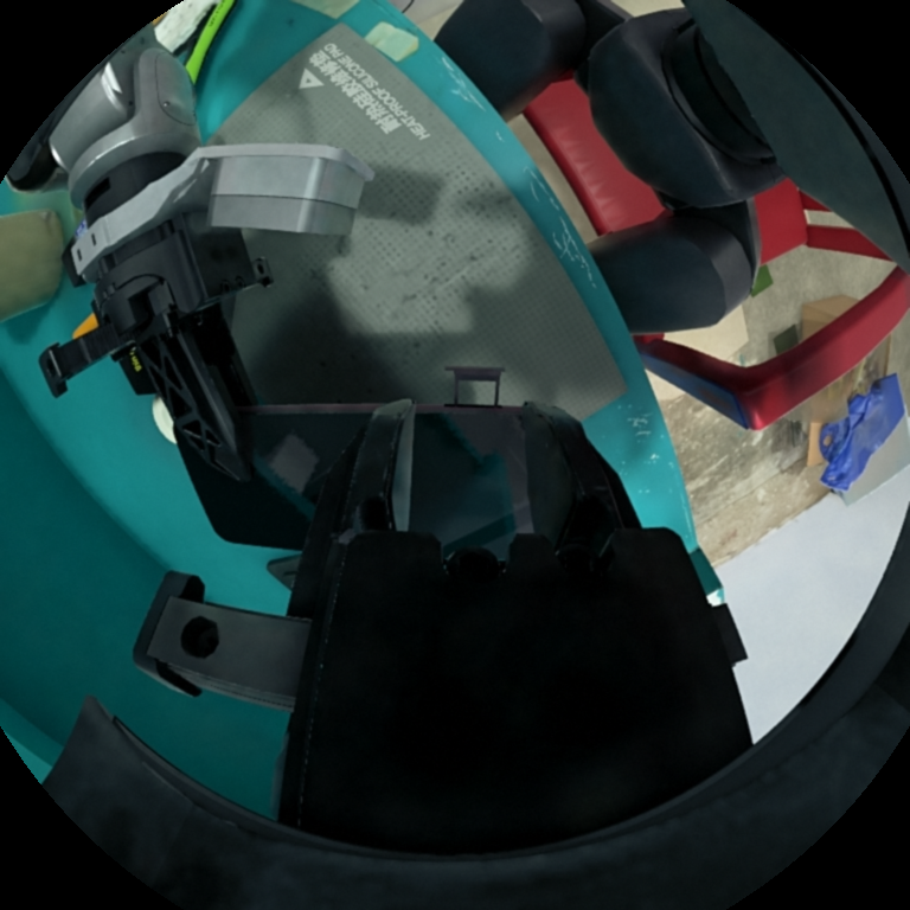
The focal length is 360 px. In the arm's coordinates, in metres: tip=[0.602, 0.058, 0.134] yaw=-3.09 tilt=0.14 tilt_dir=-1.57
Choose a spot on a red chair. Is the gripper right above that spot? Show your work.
Red chair: at (729, 383)
Where the gripper would land: (459, 327)
Gap right in the picture ≈ 0.318 m
Gap up in the picture ≈ -0.046 m
Picture right, in the arm's axes = (cos(yaw), sin(yaw)) = (cos(-3.09), sin(-3.09)) = (-0.999, -0.052)
Picture up, in the arm's axes = (-sin(yaw), cos(yaw)) = (0.052, -0.999)
Move = gap right × picture right + gap up × picture up = 0.318 × (-0.999, -0.052) + (-0.046) × (0.052, -0.999) = (-0.320, 0.029) m
Target = tip + move = (0.602, 0.058) + (-0.320, 0.029) = (0.282, 0.087) m
Length of the move = √((-0.320)² + 0.029²) = 0.321 m
Lined up (within 0.02 m)? 0.321 ≥ 0.02, so no
